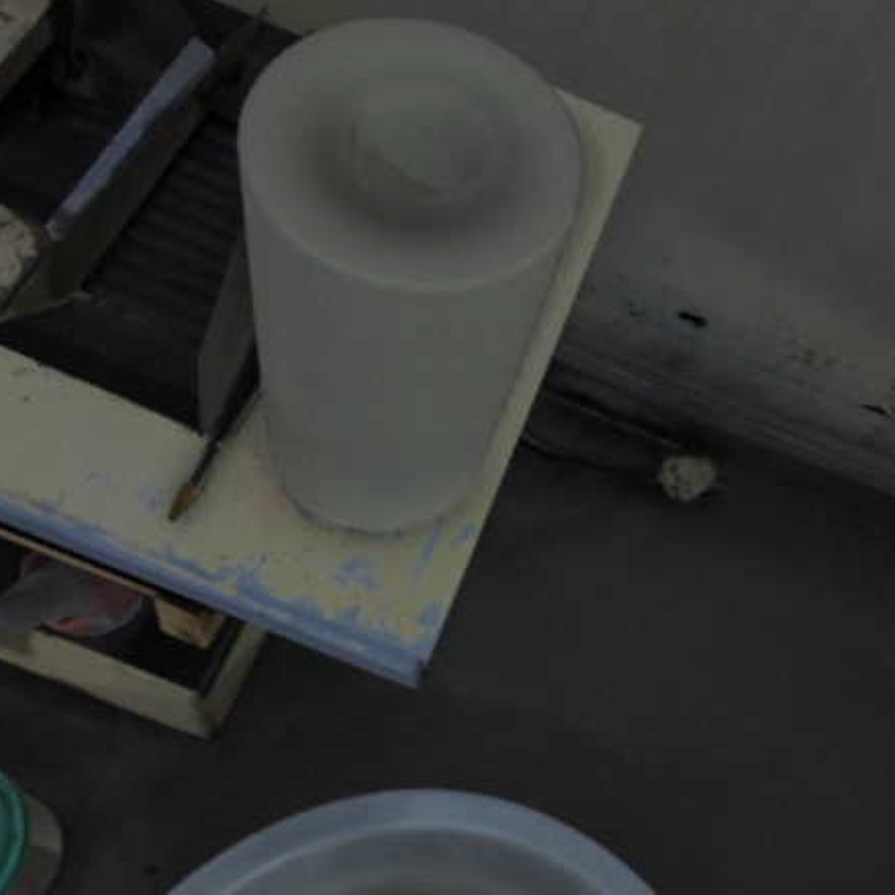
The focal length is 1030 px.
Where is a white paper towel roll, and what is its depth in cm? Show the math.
Position in the image: (374, 411)
Endpoints: (251, 287), (561, 257)
Size in the image = √((561 - 251)² + (287 - 257)²) = 311 px
Real size ≈ 9.7 cm
Distance = focal length × real size / size in the image = 1030 × 9.7 / 311 = 32.1 cm
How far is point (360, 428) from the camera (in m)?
0.350
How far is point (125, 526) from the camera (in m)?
0.426
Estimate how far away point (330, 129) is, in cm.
28.7
